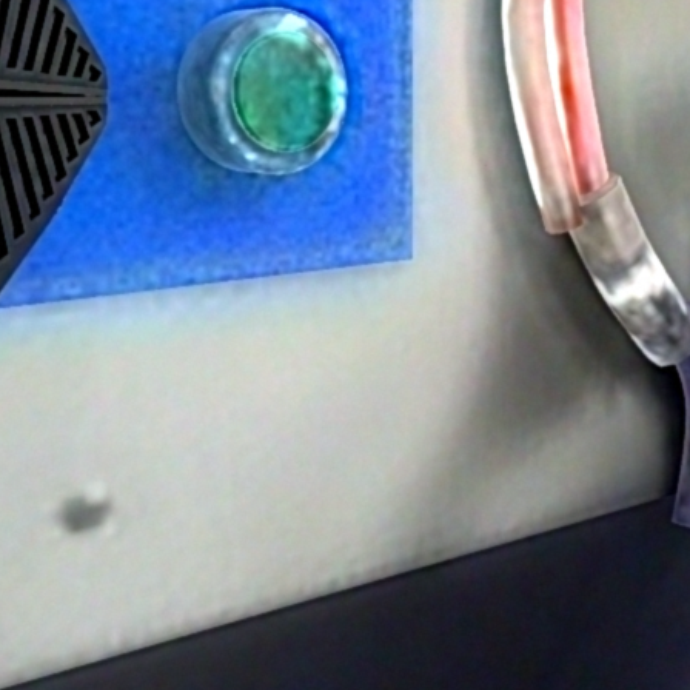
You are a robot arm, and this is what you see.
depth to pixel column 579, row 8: 11in
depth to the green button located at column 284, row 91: 10in
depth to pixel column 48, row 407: 10in
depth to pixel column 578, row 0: 11in
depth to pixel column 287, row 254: 10in
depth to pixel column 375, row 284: 11in
